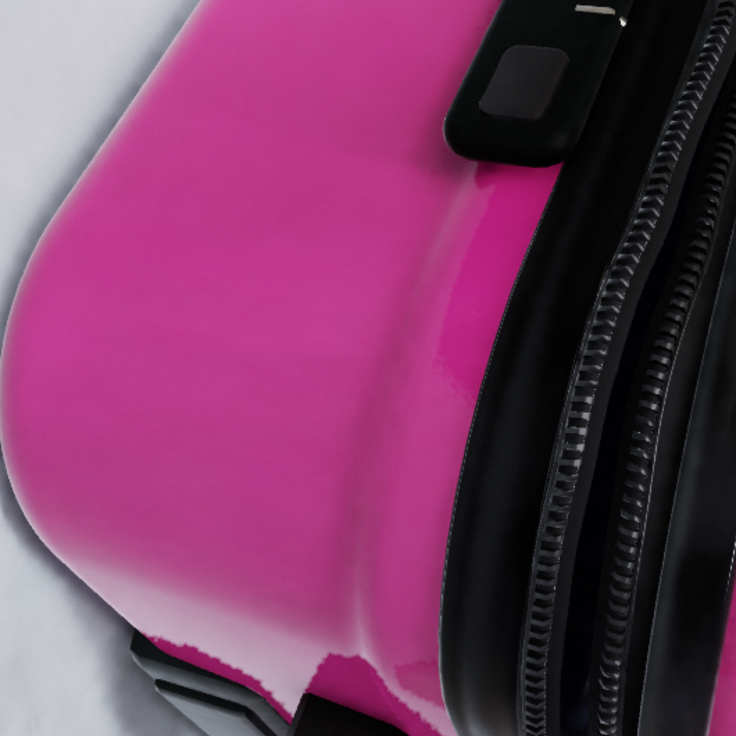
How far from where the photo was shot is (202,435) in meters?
0.199

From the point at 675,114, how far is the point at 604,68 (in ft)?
0.062

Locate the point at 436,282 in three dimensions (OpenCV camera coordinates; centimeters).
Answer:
(1.1, -1.4, 18.4)

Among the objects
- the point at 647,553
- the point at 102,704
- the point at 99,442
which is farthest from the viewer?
the point at 102,704

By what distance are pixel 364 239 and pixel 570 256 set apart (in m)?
0.039

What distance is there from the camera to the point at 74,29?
231 millimetres

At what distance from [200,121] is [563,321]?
0.306 feet

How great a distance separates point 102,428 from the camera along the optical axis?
8.19 inches

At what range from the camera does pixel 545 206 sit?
7.30 inches

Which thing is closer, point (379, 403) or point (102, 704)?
point (379, 403)

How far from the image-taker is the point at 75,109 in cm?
23.5

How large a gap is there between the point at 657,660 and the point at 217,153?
0.408 ft

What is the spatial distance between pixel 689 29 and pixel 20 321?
133 mm

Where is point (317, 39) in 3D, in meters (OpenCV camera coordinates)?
(-0.010, -0.066, 0.233)

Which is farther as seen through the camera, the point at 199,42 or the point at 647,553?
the point at 199,42

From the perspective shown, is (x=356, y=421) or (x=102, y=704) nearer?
(x=356, y=421)

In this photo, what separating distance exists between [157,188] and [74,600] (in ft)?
0.333

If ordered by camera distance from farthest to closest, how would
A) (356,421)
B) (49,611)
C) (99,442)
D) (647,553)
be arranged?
(49,611) → (99,442) → (356,421) → (647,553)

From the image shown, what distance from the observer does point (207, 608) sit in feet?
0.726

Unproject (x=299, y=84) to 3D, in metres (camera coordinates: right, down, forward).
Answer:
(-0.013, -0.056, 0.227)

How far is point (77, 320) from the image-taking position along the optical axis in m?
0.211

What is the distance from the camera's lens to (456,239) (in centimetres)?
18.8

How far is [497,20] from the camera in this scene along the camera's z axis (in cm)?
20.7
